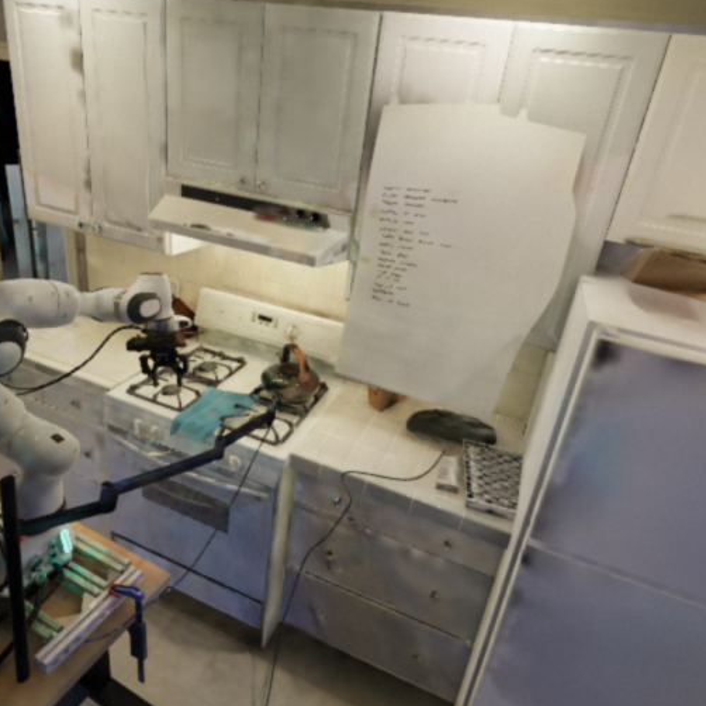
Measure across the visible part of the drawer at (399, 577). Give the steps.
True size ≈ 70.1 cm
Edges: (289, 533), (485, 611)
Size in pixels = √((485 - 289)² + (611 - 533)²) = 211 px
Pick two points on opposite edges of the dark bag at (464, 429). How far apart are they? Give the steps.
True size ≈ 33.4 cm
Edges: (406, 420), (496, 435)
Size in pixels = √((496 - 406)² + (435 - 420)²) = 91 px
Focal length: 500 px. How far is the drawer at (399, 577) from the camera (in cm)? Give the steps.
Distance from the camera = focal length · true size / size in pixels = 500 · 70.1 / 211 = 166.1 cm
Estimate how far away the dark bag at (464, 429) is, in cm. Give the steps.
Distance from the camera = focal length · true size / size in pixels = 500 · 33.4 / 91 = 183.5 cm
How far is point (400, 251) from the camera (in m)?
1.612
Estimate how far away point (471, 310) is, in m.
1.578
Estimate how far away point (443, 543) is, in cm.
154.5
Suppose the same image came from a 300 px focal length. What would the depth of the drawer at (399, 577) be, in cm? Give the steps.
Distance from the camera = focal length · true size / size in pixels = 300 · 70.1 / 211 = 99.7 cm
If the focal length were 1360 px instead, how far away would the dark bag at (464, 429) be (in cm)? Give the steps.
Distance from the camera = focal length · true size / size in pixels = 1360 · 33.4 / 91 = 499.2 cm
